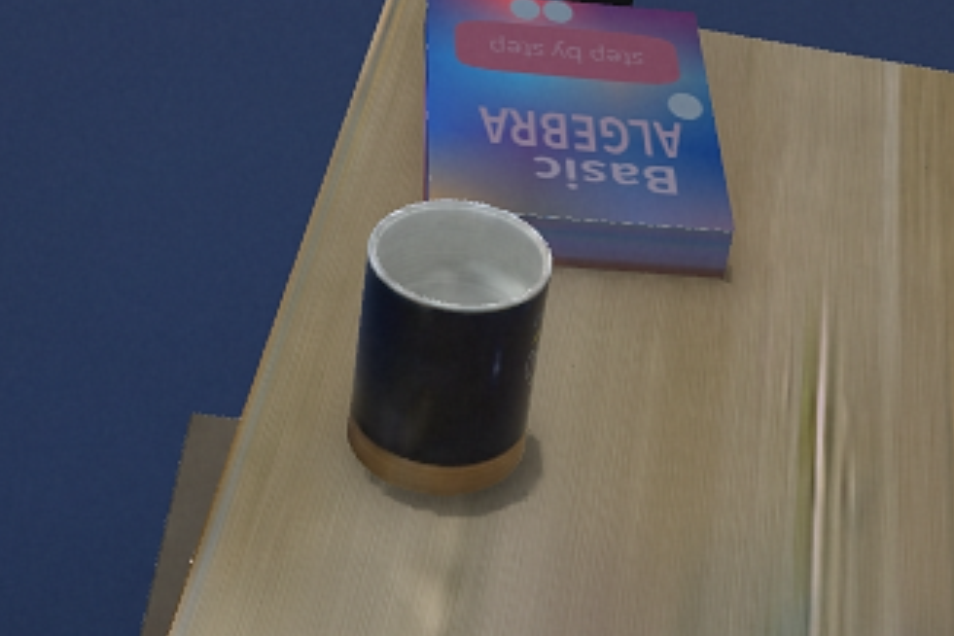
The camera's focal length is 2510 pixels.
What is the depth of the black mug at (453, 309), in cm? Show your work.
Real size: about 12.8 cm
Edge pixels: (432, 495), (466, 202)
Size in pixels = sqrt((466 - 432)^2 + (495 - 202)^2) = 295 px
Depth = focal length * real size / size in pixels = 2510 * 12.8 / 295 = 108.9 cm
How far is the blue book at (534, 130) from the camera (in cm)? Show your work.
Real size: about 15.3 cm
Edge pixels: (423, 122), (720, 144)
Size in pixels = sqrt((720 - 423)^2 + (144 - 122)^2) = 298 px
Depth = focal length * real size / size in pixels = 2510 * 15.3 / 298 = 128.9 cm
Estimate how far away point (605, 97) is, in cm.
131.8
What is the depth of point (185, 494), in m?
1.46
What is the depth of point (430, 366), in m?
1.05
